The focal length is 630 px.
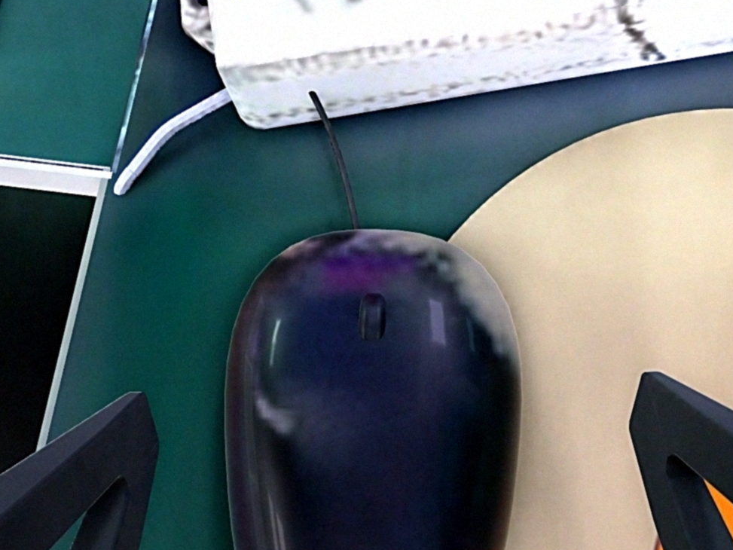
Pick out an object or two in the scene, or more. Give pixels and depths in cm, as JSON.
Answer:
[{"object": "thin white cable", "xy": [190, 114], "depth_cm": 17.0}, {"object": "black mouse", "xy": [385, 455], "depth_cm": 12.6}]

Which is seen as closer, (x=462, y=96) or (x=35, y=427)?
(x=462, y=96)

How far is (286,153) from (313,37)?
0.038m

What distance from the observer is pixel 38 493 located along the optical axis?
0.080 meters

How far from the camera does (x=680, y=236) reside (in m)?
0.165

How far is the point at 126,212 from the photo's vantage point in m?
0.174

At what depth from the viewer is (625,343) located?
6.24 inches

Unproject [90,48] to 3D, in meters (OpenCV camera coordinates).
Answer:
(-0.080, -0.066, 0.186)

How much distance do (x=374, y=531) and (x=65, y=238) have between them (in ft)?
3.058

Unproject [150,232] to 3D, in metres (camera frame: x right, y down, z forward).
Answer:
(-0.058, -0.011, 0.173)

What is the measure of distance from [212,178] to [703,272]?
135 millimetres

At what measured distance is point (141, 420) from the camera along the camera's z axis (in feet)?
0.364

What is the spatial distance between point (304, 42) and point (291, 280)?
5.5 cm

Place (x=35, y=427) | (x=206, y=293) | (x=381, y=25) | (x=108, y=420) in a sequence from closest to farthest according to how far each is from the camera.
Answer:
(x=108, y=420) < (x=381, y=25) < (x=206, y=293) < (x=35, y=427)

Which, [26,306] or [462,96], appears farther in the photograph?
[26,306]

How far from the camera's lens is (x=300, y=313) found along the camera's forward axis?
14.2 centimetres

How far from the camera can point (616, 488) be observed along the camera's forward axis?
15.0 centimetres

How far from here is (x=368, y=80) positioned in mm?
158
